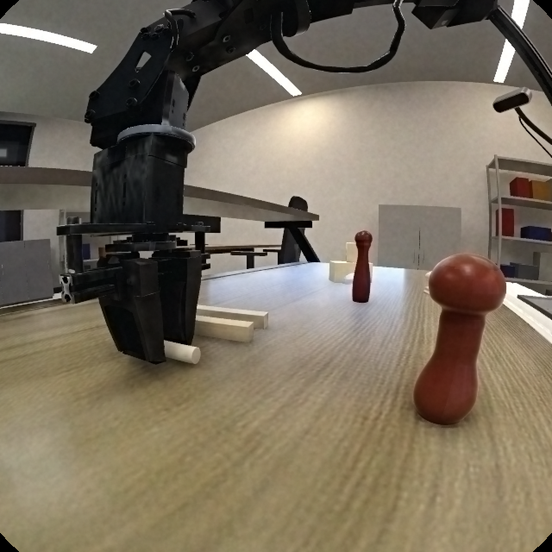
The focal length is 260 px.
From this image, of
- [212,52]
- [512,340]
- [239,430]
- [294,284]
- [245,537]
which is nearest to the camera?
[245,537]

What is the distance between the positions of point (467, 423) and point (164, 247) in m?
0.14

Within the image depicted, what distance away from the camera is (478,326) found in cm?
6.3

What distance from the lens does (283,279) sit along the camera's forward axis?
15.90 inches

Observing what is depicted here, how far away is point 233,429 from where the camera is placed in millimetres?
74

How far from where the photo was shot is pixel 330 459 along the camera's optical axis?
0.06 m

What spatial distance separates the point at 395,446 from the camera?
0.06m

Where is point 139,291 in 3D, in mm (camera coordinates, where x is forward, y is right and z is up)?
(92, -54, -6)

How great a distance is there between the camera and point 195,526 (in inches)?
1.42

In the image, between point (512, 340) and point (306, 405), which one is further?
point (512, 340)

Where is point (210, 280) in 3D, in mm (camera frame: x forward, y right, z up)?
(376, -98, -7)

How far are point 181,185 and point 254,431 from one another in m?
0.11

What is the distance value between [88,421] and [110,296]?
0.165 ft

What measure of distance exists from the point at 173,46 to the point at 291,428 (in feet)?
0.54

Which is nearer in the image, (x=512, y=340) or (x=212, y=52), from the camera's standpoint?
(x=212, y=52)

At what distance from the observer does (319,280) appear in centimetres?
39.1

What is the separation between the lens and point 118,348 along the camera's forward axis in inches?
4.24
